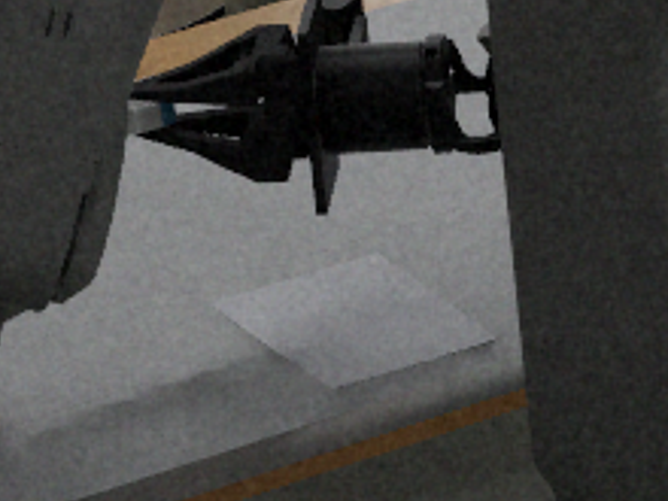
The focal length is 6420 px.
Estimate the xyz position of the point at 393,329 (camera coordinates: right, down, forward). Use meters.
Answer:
(0.031, 0.042, 3.413)

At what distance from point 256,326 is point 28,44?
79.2 cm

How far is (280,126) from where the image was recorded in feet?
10.941

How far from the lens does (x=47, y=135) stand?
2.681 metres

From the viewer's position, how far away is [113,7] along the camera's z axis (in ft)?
8.714

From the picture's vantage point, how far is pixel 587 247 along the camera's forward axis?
9.402 ft

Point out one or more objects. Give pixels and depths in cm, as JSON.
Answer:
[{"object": "white paper sheet", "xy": [344, 320], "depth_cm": 343.1}]

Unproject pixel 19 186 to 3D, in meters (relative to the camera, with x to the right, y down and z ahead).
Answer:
(-0.132, -0.027, 2.694)

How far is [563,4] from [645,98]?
0.227 feet

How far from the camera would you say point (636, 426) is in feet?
9.424

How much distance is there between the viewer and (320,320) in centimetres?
343.5

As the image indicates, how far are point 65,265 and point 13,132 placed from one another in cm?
12.1

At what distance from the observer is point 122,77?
267.9cm

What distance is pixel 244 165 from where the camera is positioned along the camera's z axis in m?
3.347

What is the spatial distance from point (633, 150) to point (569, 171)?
0.214 feet
